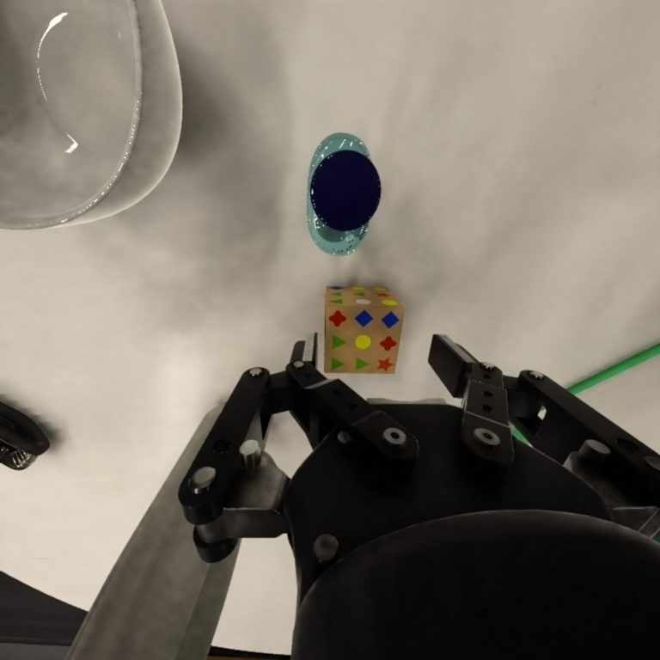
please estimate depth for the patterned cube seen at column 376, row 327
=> Roughly 17.0 cm.
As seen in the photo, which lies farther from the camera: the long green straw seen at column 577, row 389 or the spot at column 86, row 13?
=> The long green straw seen at column 577, row 389.
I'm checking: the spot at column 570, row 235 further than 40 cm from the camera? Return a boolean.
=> False
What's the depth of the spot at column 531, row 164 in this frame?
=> Roughly 17.9 cm.
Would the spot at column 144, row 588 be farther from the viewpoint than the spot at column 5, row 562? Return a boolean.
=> False
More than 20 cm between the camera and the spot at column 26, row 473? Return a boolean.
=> True
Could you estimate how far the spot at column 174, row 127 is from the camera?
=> Roughly 12.5 cm.
